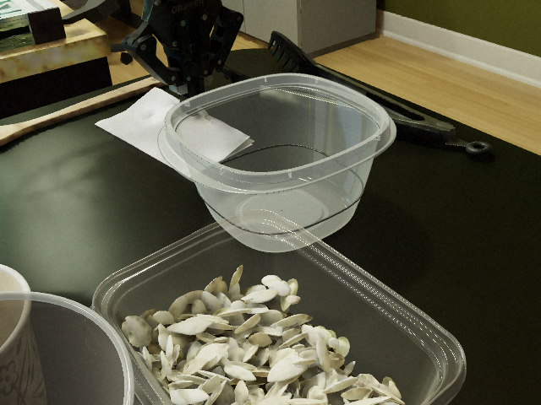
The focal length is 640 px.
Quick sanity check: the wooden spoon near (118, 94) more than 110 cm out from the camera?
no
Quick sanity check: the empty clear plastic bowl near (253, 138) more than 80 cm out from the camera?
no
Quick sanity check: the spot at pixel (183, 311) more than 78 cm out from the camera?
no
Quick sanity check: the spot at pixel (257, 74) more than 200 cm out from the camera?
no
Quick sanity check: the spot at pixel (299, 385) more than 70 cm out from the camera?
no
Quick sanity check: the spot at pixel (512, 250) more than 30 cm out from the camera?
yes
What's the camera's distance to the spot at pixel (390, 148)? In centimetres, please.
approximately 61.9 cm
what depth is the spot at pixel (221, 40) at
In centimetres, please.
approximately 65.2 cm
